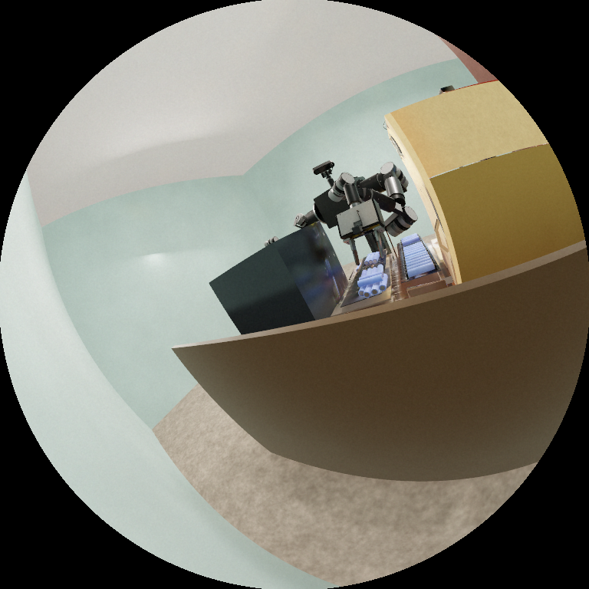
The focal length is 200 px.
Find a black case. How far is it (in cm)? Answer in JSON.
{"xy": [296, 278], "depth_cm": 46.8}
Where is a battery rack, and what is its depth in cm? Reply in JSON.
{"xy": [439, 265], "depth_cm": 44.4}
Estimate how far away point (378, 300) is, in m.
0.48
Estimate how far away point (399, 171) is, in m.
0.88
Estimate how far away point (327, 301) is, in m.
0.55
